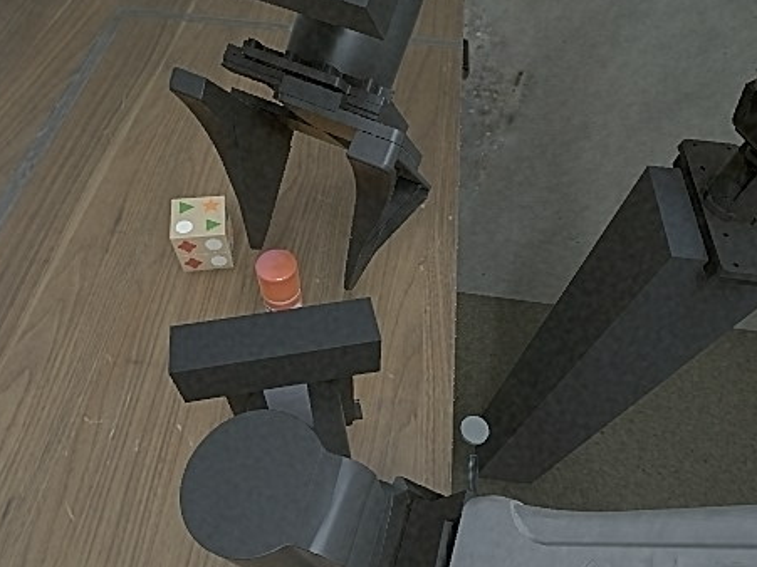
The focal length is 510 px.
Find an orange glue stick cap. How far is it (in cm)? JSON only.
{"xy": [284, 275], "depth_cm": 32.8}
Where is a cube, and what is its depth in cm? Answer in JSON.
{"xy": [208, 249], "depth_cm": 47.5}
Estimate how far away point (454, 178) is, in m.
0.580
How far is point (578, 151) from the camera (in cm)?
109.4
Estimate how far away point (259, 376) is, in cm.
22.5
